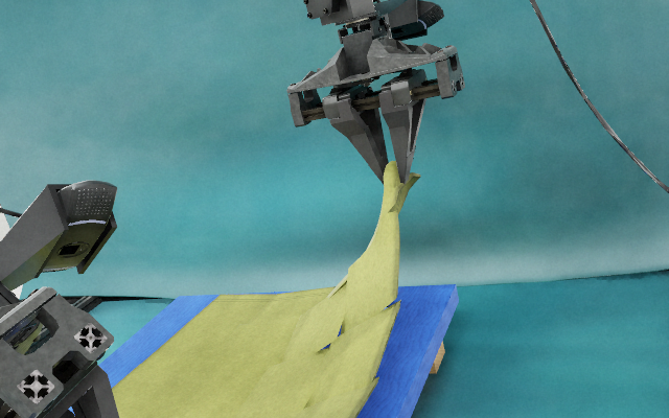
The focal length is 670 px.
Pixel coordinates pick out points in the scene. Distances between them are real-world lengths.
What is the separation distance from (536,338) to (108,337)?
0.525 metres

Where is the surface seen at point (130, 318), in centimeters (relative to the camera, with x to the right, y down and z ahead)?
(-30.7, 16.4, 101.0)

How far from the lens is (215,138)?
940 mm

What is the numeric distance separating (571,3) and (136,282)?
73.8cm

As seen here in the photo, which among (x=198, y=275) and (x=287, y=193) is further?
(x=198, y=275)

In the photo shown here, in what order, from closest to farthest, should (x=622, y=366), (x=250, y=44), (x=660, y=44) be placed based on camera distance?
(x=622, y=366)
(x=660, y=44)
(x=250, y=44)

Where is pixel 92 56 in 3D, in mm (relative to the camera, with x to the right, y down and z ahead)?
(-346, -217, 961)

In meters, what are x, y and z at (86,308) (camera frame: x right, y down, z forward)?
(-0.397, 0.159, 1.074)

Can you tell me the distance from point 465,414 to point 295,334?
0.175 metres

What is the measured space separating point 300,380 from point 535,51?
1.490ft

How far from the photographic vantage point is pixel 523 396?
617mm

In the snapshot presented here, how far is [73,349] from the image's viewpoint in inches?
10.76

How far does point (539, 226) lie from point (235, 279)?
439mm

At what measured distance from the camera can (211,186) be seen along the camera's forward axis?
0.973 meters

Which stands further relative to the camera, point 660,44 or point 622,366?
point 660,44

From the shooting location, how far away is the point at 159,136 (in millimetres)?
972

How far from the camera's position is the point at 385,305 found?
0.533 metres

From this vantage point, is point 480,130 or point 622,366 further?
point 480,130

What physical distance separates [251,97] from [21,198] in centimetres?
47.8

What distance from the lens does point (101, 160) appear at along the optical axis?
1025 millimetres

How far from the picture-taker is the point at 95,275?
1.090 meters

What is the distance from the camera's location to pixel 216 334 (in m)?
0.713

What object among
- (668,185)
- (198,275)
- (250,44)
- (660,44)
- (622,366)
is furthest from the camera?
(198,275)
